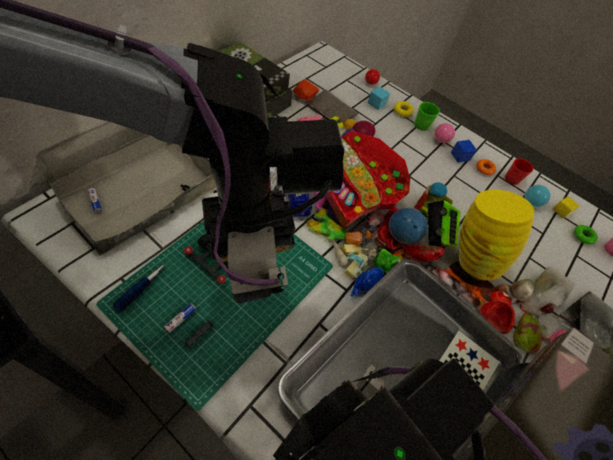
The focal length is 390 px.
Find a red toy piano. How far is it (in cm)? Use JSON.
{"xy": [384, 170], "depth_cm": 70.5}
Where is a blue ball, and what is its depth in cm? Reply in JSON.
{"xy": [408, 225], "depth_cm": 64.9}
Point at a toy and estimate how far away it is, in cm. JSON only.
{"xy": [377, 101], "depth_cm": 89.8}
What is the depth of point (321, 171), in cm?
37.5
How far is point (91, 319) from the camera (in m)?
1.090
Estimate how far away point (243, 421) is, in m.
0.515
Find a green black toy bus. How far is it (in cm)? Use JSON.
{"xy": [446, 233], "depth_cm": 67.2}
